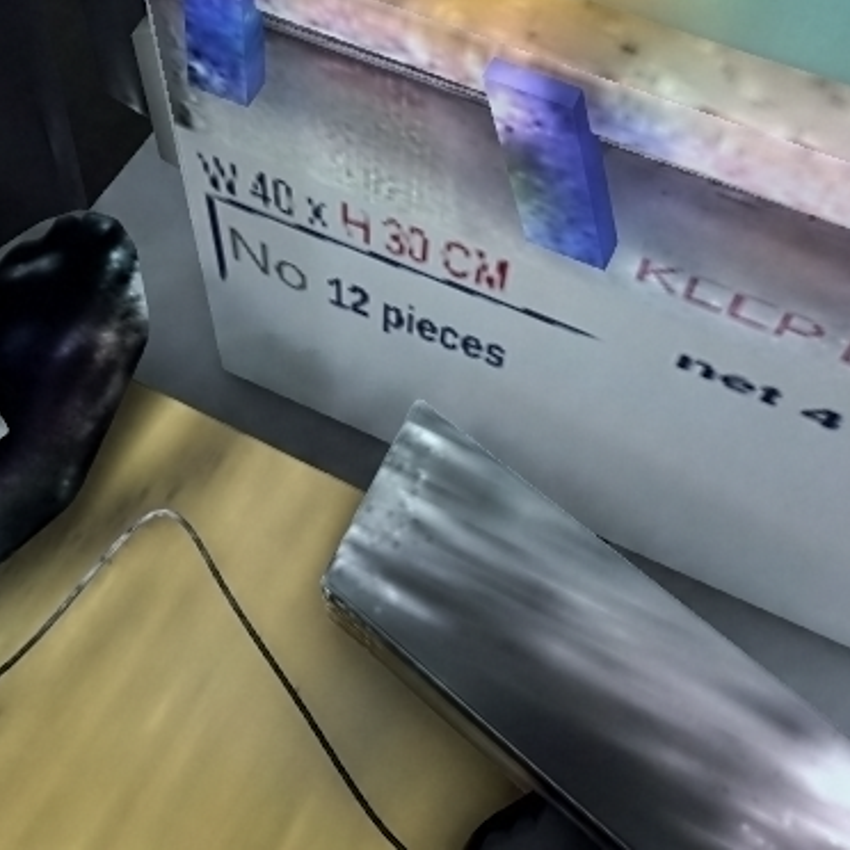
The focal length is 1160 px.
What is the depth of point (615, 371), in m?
0.495
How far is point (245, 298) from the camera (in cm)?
59.5
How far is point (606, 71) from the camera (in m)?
0.358
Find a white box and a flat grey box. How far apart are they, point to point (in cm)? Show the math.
White box: pixel (675, 273), depth ≈ 42.5 cm
Flat grey box: pixel (732, 755), depth ≈ 42.8 cm
Offset in the image plane ≈ 17.9 cm
Depth offset = 42.8 - 42.5 = 0.3 cm
Straight-line distance = √(offset in the image plane² + depth offset²) = √(17.9² + 0.3²) = 17.9 cm
